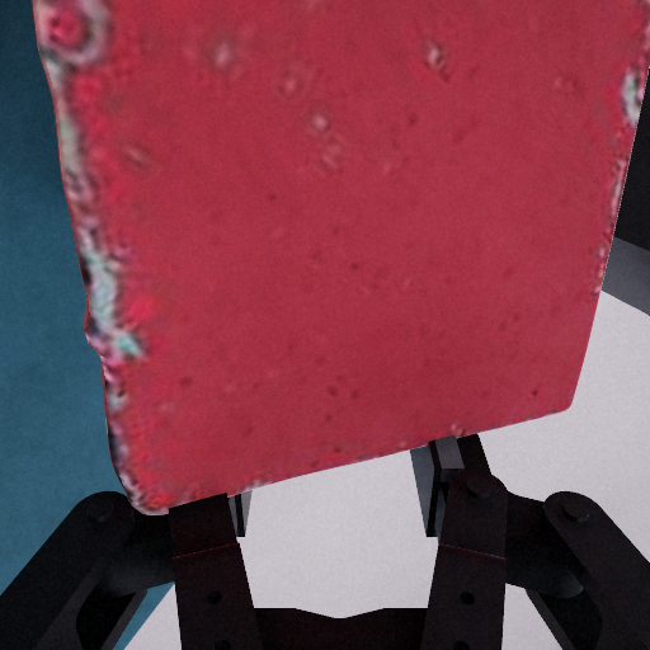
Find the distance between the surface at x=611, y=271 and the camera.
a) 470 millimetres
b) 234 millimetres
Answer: a
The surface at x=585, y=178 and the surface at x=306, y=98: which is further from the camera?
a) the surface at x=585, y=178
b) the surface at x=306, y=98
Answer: a
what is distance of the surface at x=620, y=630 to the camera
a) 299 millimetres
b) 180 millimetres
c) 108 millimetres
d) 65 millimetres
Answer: c
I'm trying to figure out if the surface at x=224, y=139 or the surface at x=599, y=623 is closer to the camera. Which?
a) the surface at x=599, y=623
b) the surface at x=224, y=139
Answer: b
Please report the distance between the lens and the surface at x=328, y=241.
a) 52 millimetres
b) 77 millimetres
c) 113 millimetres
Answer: c
